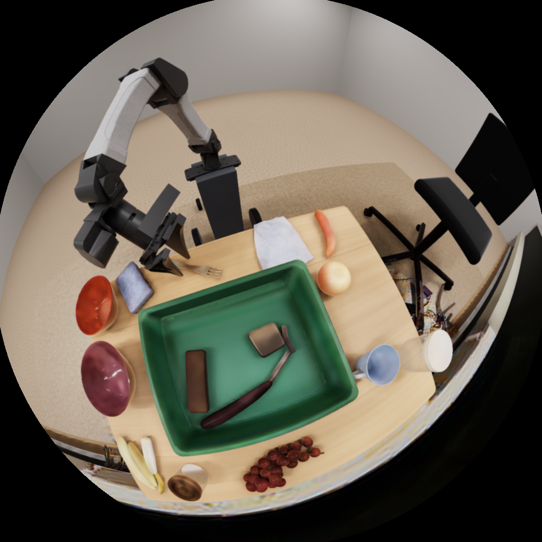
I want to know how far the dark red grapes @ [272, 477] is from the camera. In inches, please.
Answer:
About 7.3 in.
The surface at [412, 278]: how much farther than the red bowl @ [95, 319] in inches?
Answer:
About 23.6 in.
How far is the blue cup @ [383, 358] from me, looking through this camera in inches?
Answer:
About 11.7 in.
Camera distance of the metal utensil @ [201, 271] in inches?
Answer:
About 15.7 in.
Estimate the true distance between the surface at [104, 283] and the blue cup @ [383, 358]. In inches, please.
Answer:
About 25.2 in.
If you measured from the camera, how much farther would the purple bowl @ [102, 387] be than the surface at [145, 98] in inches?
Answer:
About 2.7 in.
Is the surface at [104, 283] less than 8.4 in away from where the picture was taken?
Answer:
No.
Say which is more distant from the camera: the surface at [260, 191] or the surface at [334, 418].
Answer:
The surface at [260, 191].
